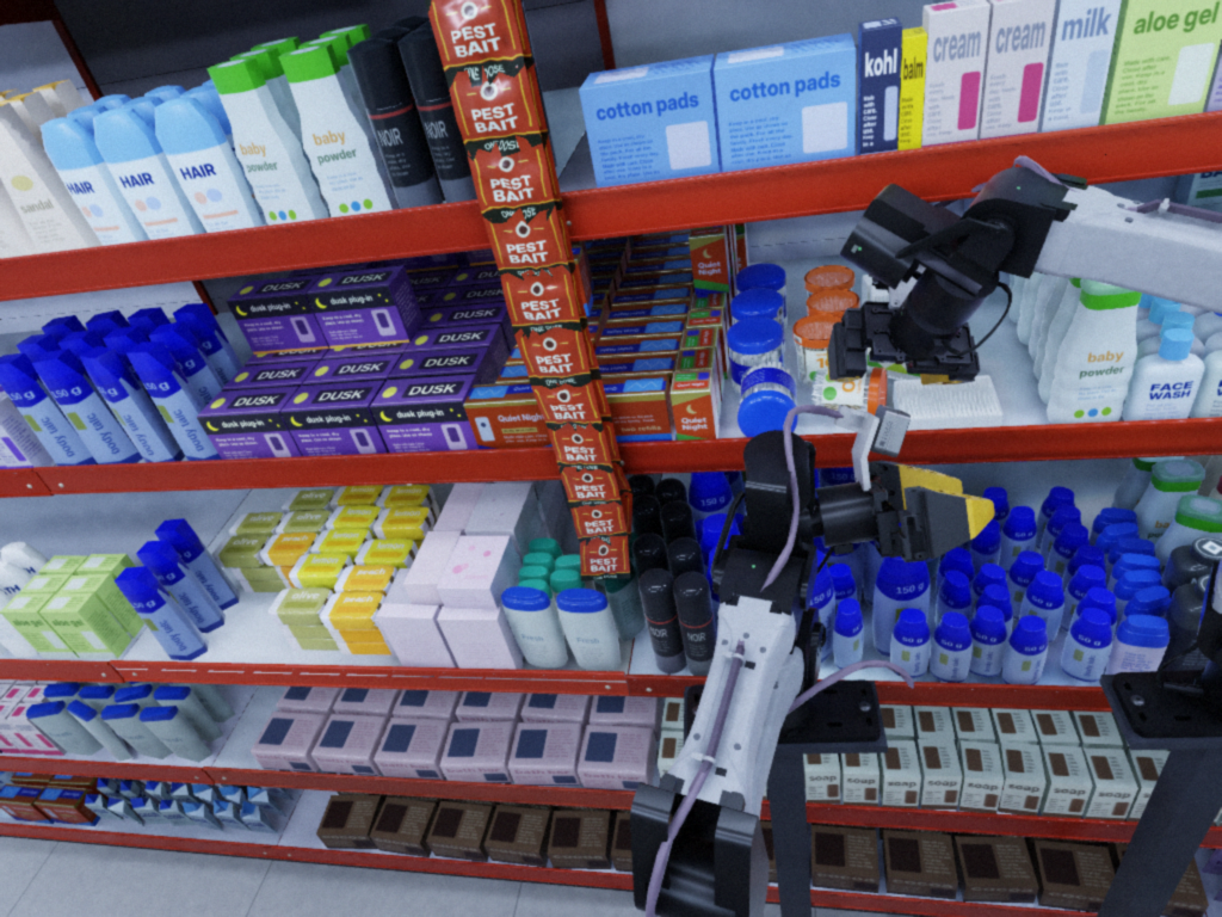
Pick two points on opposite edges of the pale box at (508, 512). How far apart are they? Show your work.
True size ≈ 8.8 cm
Edge pixels: (477, 501), (531, 521)
Size in the image = √((531 − 477)² + (521 − 501)²) = 58 px
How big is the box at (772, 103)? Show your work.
True size ≈ 12.2 cm
Edge pixels: (717, 111), (855, 93)
Size in the image = √((855 − 717)² + (111 − 93)²) = 139 px
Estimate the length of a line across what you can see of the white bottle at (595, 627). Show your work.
True size ≈ 7.3 cm
Edge pixels: (565, 635), (614, 623)
Size in the image = √((614 − 565)² + (635 − 623)²) = 50 px
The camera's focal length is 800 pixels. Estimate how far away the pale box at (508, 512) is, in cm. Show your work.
Depth = focal length × true size / size in the image = 800 × 8.8 / 58 = 121.4 cm
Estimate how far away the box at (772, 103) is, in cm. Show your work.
Depth = focal length × true size / size in the image = 800 × 12.2 / 139 = 70.2 cm
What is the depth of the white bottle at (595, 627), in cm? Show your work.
Depth = focal length × true size / size in the image = 800 × 7.3 / 50 = 116.8 cm
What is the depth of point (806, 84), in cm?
71.0
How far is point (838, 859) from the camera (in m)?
1.428
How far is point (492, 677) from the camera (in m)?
1.175
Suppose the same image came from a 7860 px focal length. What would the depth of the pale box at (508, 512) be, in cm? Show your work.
Depth = focal length × true size / size in the image = 7860 × 8.8 / 58 = 1192.6 cm
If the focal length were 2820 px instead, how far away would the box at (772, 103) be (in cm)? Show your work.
Depth = focal length × true size / size in the image = 2820 × 12.2 / 139 = 247.5 cm
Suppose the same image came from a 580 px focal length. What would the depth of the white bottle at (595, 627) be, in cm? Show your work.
Depth = focal length × true size / size in the image = 580 × 7.3 / 50 = 84.7 cm
